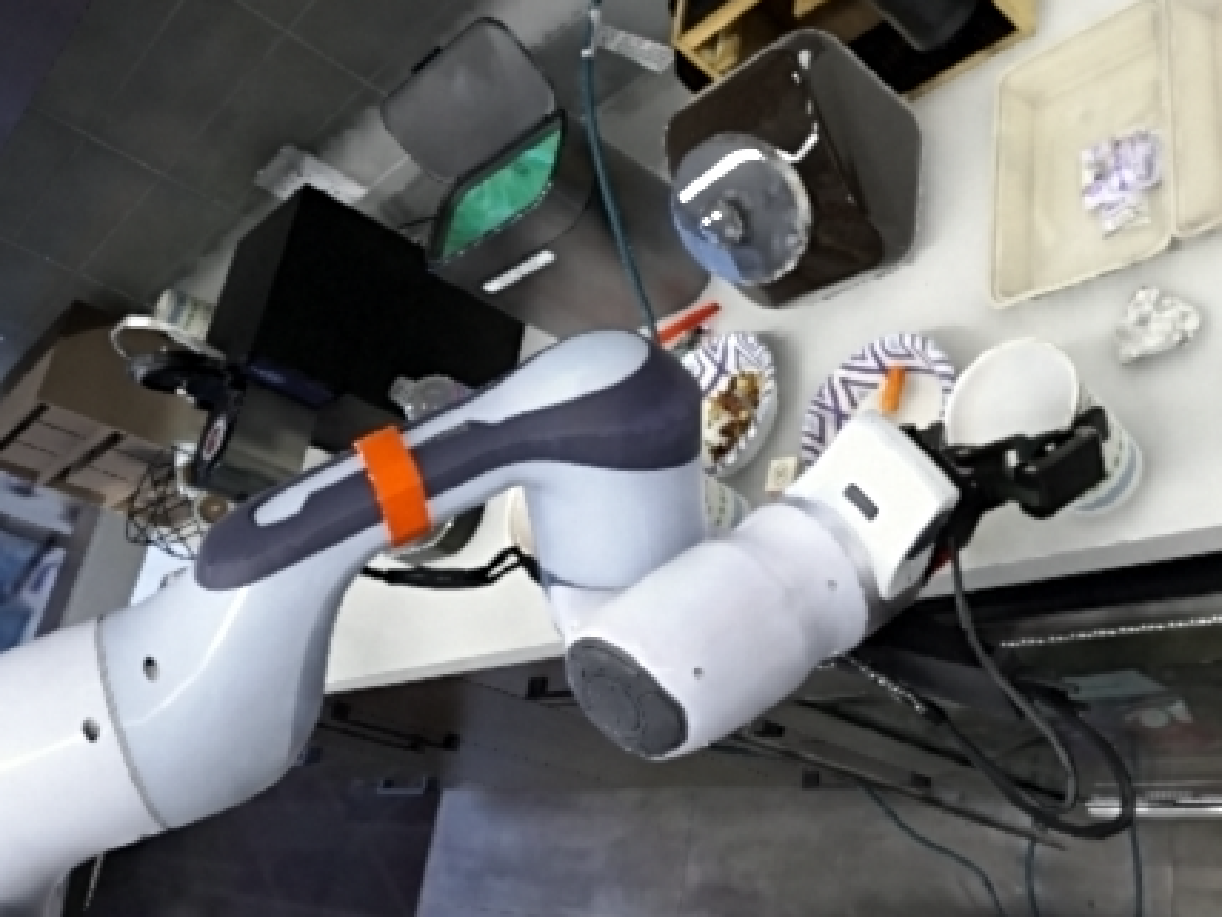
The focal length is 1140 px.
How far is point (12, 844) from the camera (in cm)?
50.7
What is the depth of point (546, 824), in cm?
246.9
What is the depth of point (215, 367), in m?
1.289
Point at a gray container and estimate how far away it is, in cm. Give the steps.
Position in the image: (475, 115)
Edges: (456, 34), (548, 336)
Apparent size = sqrt((548 - 456)^2 + (336 - 34)^2) = 316 px
Real size: about 33.8 cm
Depth = focal length * real size / apparent size = 1140 * 33.8 / 316 = 121.9 cm
